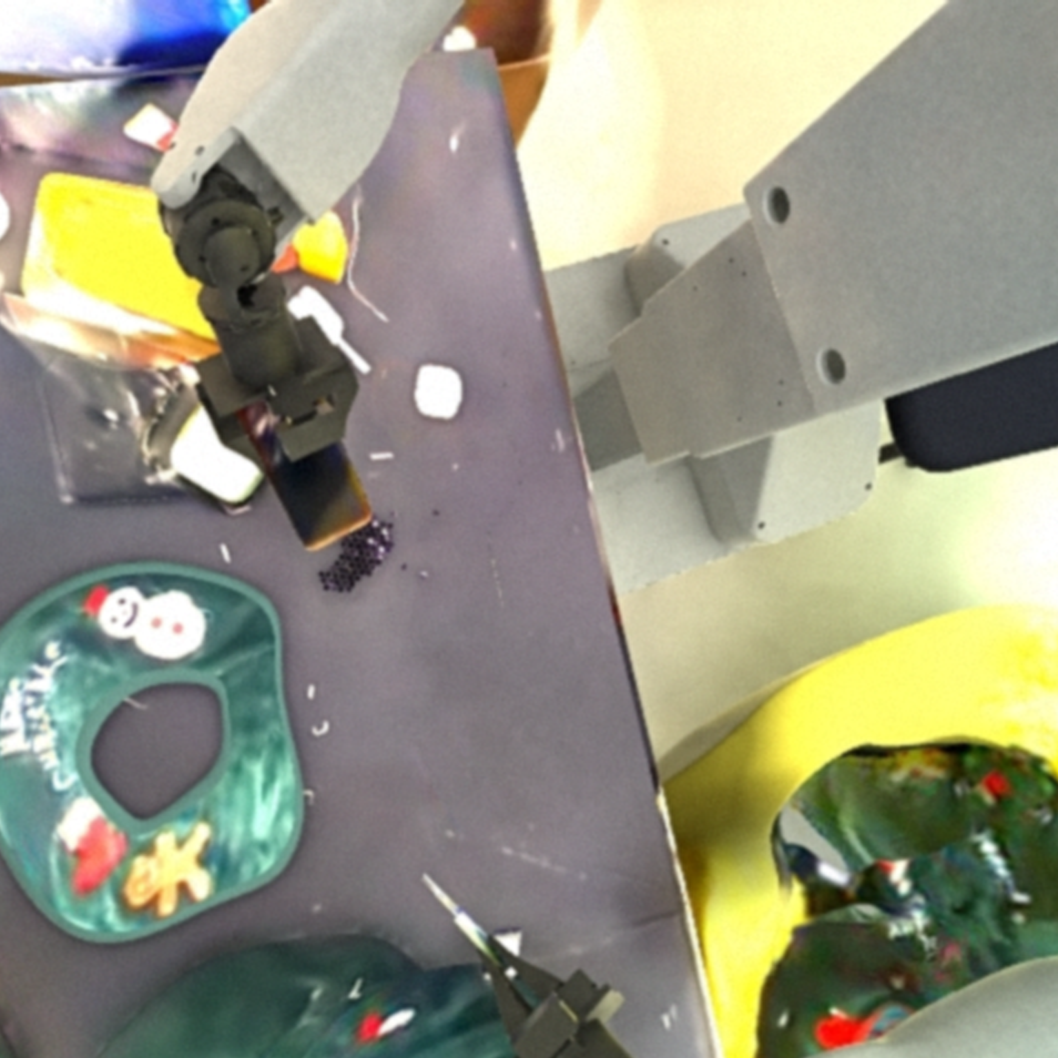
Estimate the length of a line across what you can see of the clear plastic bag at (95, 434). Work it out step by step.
Actual size: about 15.6 cm
Endpoints: (95, 326), (95, 503)
Size in pixels = 503 - 326 = 177 px
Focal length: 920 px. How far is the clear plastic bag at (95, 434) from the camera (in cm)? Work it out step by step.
Depth = focal length * actual size / size in pixels = 920 * 15.6 / 177 = 81.1 cm
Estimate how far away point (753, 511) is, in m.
1.296
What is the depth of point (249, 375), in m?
0.683
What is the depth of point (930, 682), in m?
1.413
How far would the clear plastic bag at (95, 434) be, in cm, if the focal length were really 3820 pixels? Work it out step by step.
Depth = focal length * actual size / size in pixels = 3820 * 15.6 / 177 = 336.7 cm
